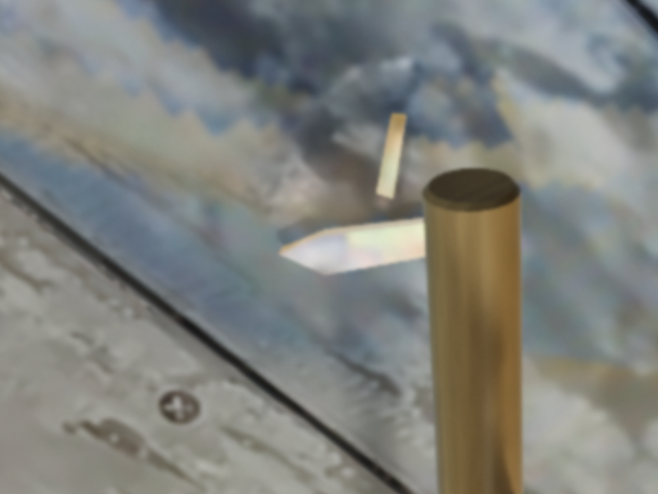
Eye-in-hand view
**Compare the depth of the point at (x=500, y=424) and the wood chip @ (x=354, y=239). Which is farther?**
wood chip @ (x=354, y=239)

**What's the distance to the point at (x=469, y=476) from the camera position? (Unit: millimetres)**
127

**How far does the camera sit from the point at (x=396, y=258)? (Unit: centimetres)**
17.0

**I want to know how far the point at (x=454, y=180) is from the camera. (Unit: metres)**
0.115

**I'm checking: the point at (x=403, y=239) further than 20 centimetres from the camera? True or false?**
False.

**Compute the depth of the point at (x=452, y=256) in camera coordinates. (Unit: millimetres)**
113

